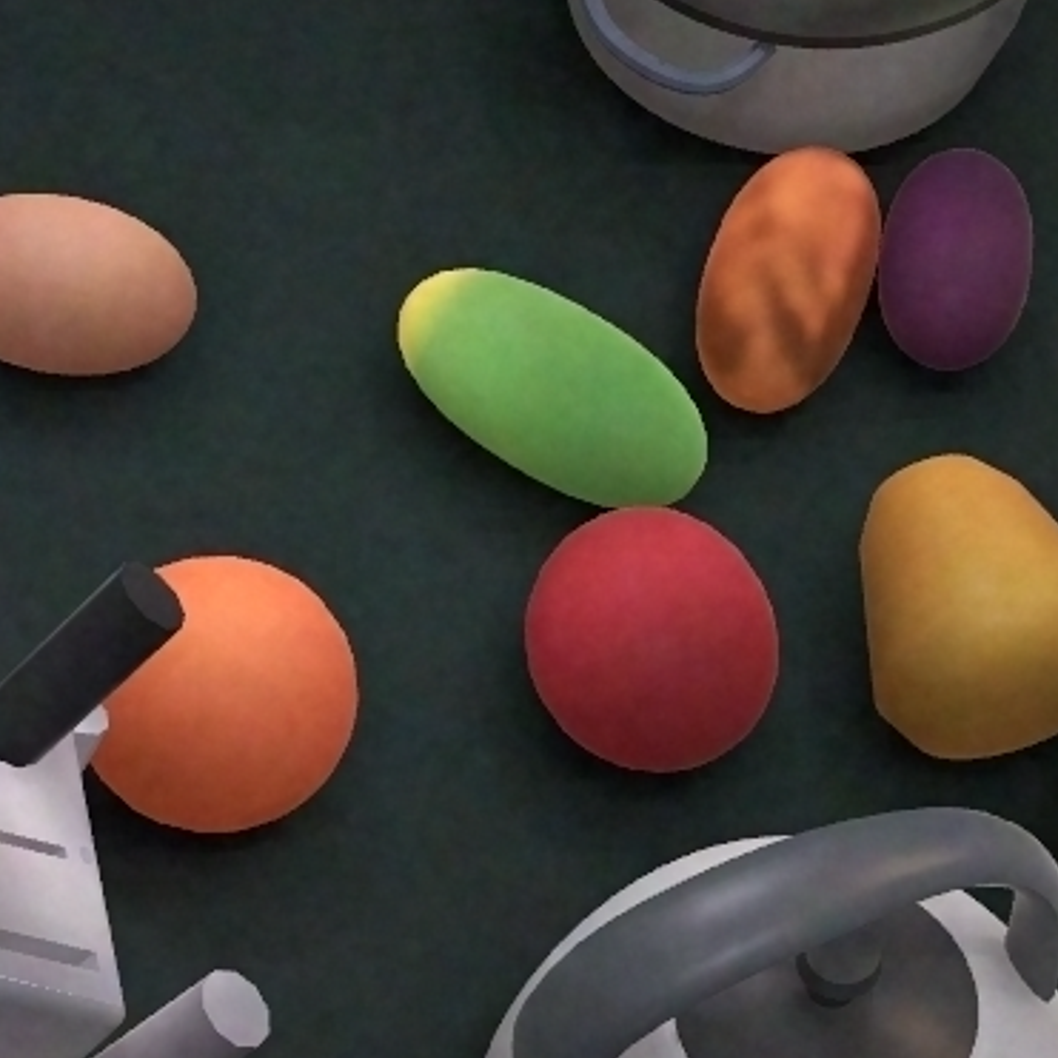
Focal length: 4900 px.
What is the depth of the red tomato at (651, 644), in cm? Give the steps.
Real span ~ 5.5 cm
Edges: (651, 507), (651, 769)
Span in pixels = 769 - 507 = 262 px
Distance = focal length * real span / span in pixels = 4900 * 5.5 / 262 = 102.9 cm
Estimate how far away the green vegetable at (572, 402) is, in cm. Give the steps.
Real span ~ 7.6 cm
Edges: (411, 295), (695, 484)
Span in pixels = sqrt((695 - 411)**2 + (484 - 295)**2) = 341 px
Distance = focal length * real span / span in pixels = 4900 * 7.6 / 341 = 109.2 cm
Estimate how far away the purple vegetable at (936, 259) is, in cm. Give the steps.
Real span ~ 3.4 cm
Edges: (879, 259), (1032, 259)
Span in pixels = 1032 - 879 = 153 px
Distance = focal length * real span / span in pixels = 4900 * 3.4 / 153 = 108.9 cm
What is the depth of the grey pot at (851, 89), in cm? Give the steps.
Real span ~ 9.3 cm
Edges: (581, 40), (988, 63)
Span in pixels = sqrt((988 - 581)**2 + (63 - 40)**2) = 408 px
Distance = focal length * real span / span in pixels = 4900 * 9.3 / 408 = 111.7 cm
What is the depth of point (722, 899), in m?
0.88
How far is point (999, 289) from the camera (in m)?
1.08
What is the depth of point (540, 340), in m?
1.06
